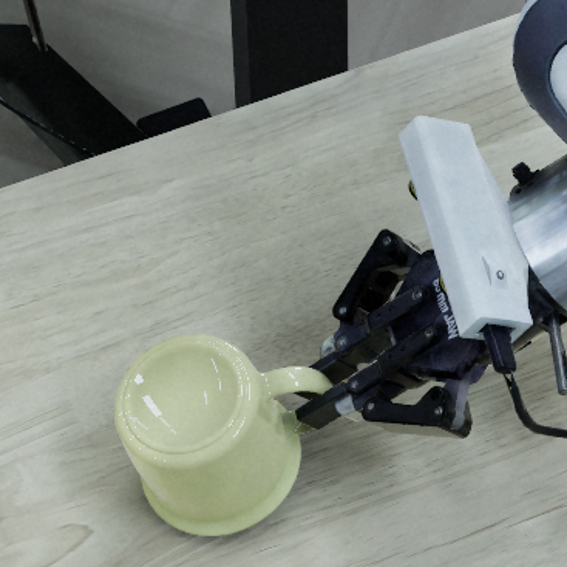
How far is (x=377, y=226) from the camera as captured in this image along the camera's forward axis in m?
2.239

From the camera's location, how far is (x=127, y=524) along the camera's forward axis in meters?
2.127

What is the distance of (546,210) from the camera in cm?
198.4

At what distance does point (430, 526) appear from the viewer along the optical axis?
212.2 centimetres

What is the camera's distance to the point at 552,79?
1924 millimetres

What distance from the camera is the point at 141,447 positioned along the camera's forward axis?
6.742 ft

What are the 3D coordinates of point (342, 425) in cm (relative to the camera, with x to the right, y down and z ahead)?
(3.5, 8.4, 216.1)

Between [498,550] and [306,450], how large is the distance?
0.426 feet

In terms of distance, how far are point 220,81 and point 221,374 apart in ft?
3.696

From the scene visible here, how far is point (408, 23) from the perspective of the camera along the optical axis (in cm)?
319.9

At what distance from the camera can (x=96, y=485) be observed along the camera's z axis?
214.2 centimetres

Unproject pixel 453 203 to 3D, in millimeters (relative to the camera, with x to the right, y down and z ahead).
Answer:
(91, -43, 1956)
